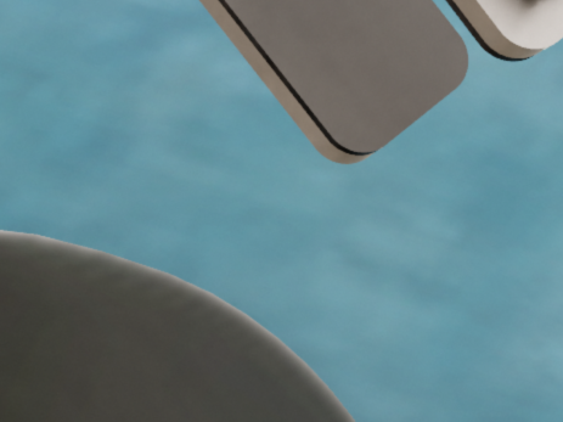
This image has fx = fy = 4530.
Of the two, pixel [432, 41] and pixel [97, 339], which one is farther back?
pixel [97, 339]
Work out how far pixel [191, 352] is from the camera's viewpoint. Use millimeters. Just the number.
709
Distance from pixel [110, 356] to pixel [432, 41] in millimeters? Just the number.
154
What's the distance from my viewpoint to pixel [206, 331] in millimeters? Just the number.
712
